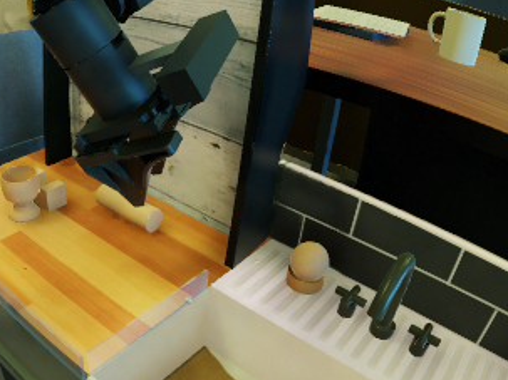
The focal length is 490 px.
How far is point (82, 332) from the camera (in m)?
0.432
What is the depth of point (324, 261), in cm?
47.5
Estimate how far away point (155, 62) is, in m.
0.342
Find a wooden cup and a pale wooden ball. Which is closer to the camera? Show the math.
Wooden cup: pixel (22, 186), depth ≈ 54.0 cm
Pale wooden ball: pixel (311, 253), depth ≈ 47.4 cm
Depths: 47.4 < 54.0
Closer to the camera: pale wooden ball
